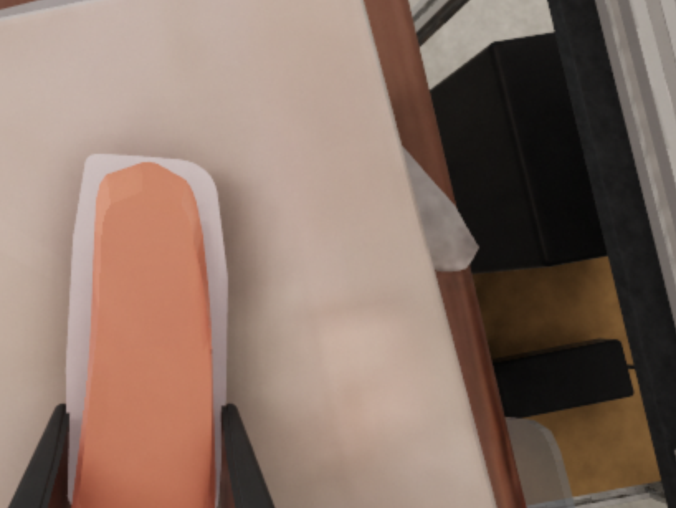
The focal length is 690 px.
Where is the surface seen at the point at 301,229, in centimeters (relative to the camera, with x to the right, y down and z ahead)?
(-1.0, -0.6, 16.1)

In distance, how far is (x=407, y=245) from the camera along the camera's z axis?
0.550ft

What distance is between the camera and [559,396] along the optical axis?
2.608 ft

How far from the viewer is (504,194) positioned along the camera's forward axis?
1.751 feet

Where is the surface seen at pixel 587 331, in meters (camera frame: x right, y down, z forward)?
(0.262, 0.083, 0.859)

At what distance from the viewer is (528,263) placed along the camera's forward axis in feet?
1.723

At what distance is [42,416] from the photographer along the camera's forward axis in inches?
5.58

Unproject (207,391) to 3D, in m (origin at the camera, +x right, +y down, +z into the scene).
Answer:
(-0.025, 0.026, 0.128)

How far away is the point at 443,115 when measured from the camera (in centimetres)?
59.4

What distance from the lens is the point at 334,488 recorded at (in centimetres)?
15.9

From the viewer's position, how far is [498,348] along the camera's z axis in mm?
829

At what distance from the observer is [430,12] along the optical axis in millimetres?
523
